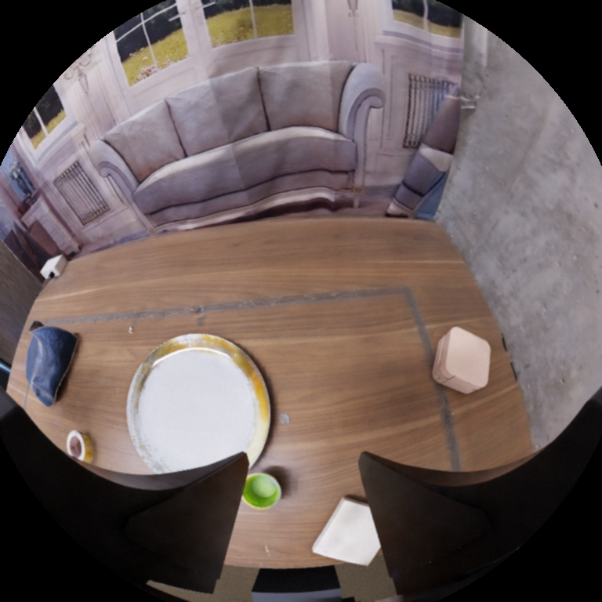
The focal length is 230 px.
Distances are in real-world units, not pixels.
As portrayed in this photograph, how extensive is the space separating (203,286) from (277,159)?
0.332 metres

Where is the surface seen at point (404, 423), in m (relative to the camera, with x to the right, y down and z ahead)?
(0.165, 0.195, 0.299)

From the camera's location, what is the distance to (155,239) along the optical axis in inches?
21.74

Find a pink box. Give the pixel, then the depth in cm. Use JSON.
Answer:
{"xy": [455, 357], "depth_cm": 30.6}

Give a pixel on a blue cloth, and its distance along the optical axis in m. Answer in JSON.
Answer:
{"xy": [49, 357], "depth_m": 0.275}

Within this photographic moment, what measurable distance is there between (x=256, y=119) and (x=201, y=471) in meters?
0.522

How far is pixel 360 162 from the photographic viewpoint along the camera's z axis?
0.445 m

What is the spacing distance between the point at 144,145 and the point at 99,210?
0.263 m

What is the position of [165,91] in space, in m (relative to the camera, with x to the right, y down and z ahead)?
(-0.257, -0.398, 0.242)

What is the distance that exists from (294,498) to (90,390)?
1.475 feet

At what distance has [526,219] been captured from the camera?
28.0cm

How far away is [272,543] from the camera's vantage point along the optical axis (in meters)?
0.193

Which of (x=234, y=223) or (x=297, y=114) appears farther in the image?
(x=234, y=223)

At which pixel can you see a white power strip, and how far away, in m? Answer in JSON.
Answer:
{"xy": [59, 267], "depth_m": 0.485}

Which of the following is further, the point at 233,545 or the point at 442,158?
the point at 442,158

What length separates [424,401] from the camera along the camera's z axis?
0.316 meters

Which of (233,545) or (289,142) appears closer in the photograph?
(233,545)

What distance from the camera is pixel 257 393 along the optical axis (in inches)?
12.78

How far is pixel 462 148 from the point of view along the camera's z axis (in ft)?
1.342

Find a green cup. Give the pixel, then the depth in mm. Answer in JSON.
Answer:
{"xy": [257, 497], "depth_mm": 232}

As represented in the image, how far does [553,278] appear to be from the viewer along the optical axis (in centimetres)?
23.3
